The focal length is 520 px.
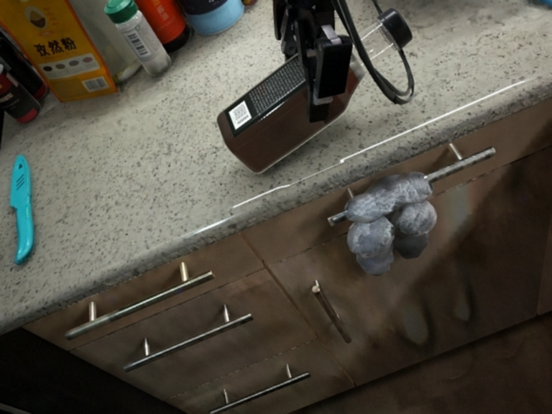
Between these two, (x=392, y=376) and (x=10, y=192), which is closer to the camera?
(x=10, y=192)

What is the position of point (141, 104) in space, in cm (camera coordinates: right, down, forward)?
(-19.1, -14.5, 73.8)

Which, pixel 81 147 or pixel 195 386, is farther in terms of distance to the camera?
pixel 195 386

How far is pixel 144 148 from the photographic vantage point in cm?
68.2

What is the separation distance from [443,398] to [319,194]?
84.7 cm

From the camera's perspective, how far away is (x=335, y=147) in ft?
1.892

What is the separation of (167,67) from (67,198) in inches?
9.28

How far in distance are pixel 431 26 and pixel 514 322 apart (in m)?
0.750

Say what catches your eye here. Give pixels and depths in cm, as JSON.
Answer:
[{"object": "grey cloth", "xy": [404, 226], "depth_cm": 63.3}, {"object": "spice jar", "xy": [149, 52], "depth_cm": 72.6}, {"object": "light blue knife", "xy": [24, 249], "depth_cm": 63.2}, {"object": "yellow package", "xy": [78, 65], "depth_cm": 74.4}, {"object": "drawer", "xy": [264, 310], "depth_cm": 80.7}]

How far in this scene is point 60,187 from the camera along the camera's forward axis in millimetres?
694

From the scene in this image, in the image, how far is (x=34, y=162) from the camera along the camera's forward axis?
744 millimetres

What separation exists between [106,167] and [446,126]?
0.427m

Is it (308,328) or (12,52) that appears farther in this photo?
(308,328)

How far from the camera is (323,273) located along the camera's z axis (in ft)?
2.523

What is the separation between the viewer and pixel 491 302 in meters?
1.010

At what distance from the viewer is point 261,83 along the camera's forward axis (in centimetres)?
55.1

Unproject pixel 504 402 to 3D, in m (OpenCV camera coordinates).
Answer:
(0.507, 0.432, 1.154)

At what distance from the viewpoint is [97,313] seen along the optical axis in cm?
69.9
